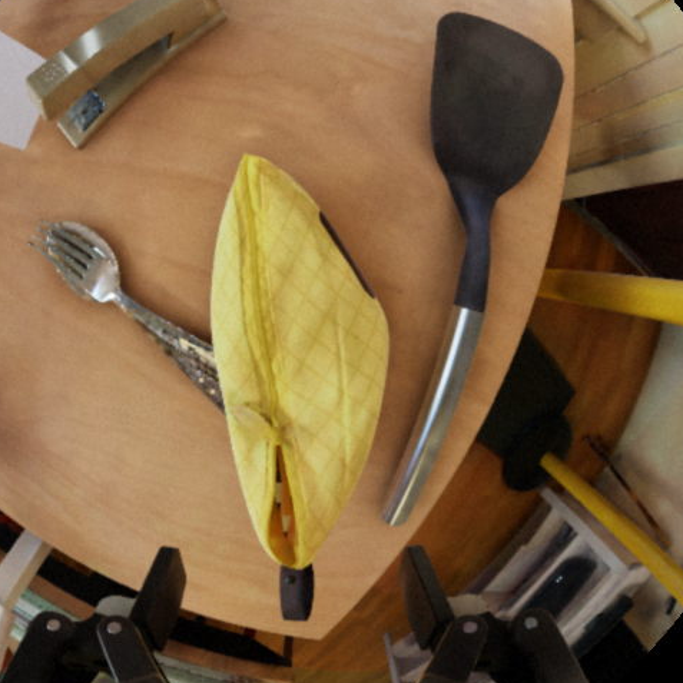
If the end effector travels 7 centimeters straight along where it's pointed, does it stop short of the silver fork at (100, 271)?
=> yes
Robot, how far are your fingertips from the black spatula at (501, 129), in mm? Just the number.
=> 248
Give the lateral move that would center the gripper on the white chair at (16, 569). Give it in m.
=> 0.325 left
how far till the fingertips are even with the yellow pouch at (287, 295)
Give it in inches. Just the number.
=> 1.7
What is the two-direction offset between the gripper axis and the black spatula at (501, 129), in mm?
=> 129 right, 200 up
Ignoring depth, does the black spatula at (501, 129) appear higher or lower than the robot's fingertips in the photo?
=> higher
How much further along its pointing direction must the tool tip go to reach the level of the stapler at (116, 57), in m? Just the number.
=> 0.055
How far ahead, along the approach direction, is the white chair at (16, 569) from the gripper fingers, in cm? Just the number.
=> 8.4
